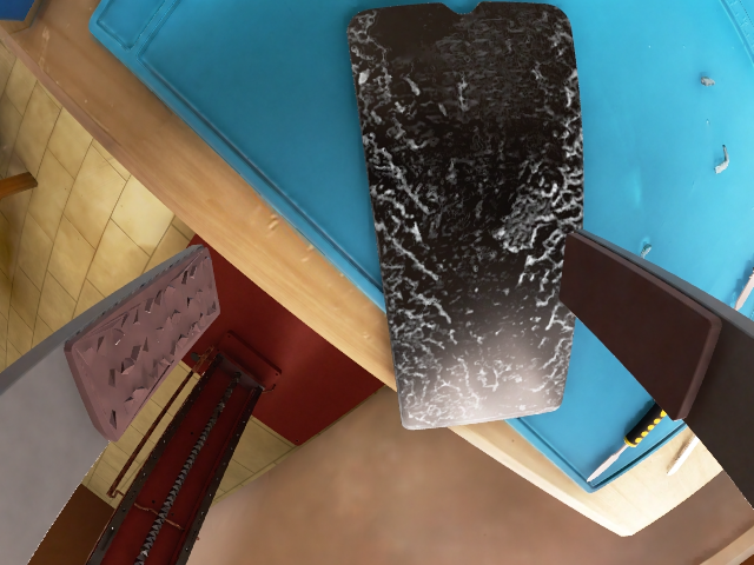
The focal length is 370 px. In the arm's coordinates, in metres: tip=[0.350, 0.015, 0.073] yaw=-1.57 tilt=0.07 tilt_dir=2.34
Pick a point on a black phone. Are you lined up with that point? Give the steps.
Black phone: at (443, 238)
Where the gripper would land: (392, 238)
Offset right in the picture ≈ 0.017 m
Offset up in the picture ≈ 0.000 m
Picture right, in the arm's axes = (cos(yaw), sin(yaw)) = (cos(-1.57), sin(-1.57)) = (0.001, -1.000)
Picture up, in the arm's axes = (-sin(yaw), cos(yaw)) = (1.000, 0.001)
Move = offset right · picture right + offset up · picture up = 0.017 · (0.001, -1.000) + 0.000 · (1.000, 0.001) = (0.000, -0.017) m
Target = tip + move = (0.350, 0.015) + (0.000, -0.017) = (0.350, -0.002) m
Length of the move = √(0.000² + (-0.017)²) = 0.017 m
Lined up (within 0.02 m)? 0.017 < 0.02, so yes
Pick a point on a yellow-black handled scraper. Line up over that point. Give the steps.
Yellow-black handled scraper: at (635, 432)
Where the gripper would land: (392, 238)
Offset right in the picture ≈ 0.128 m
Offset up in the picture ≈ -0.104 m
Picture right, in the arm's axes = (cos(yaw), sin(yaw)) = (cos(-1.57), sin(-1.57)) = (0.001, -1.000)
Picture up, in the arm's axes = (-sin(yaw), cos(yaw)) = (1.000, 0.001)
Move = offset right · picture right + offset up · picture up = 0.128 · (0.001, -1.000) + (-0.104) · (1.000, 0.001) = (-0.104, -0.128) m
Target = tip + move = (0.350, 0.015) + (-0.104, -0.128) = (0.246, -0.113) m
Length of the move = √((-0.104)² + (-0.128)²) = 0.165 m
Already lined up (within 0.02 m)? 0.165 ≥ 0.02, so no
